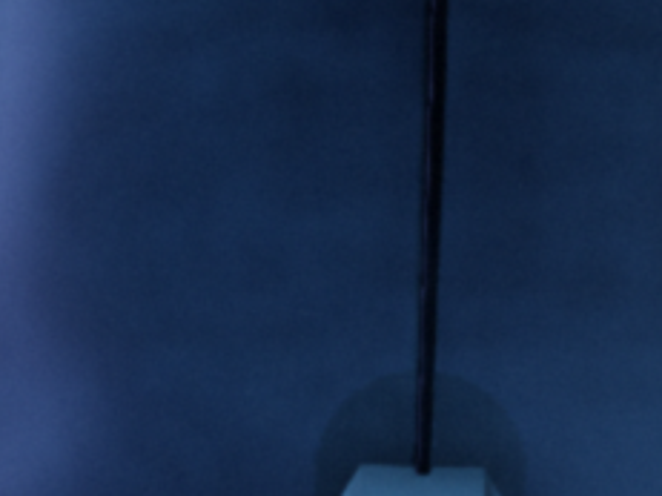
[request] I'd like the distance from the camera to the spot at pixel (545, 167).
a: 2 inches b: 3 inches
[reply] b
[request] Is distance camera to the spot at pixel (465, 15) smaller than 1 inch?
a: No b: Yes
[reply] a
[request] How far off is the spot at pixel (199, 139) from whoever took this picture? Round it.
[reply] 3 inches
[request] How far away does the spot at pixel (353, 47) sit from the point where this was shot?
a: 1 inch b: 2 inches c: 3 inches d: 5 inches
[reply] c
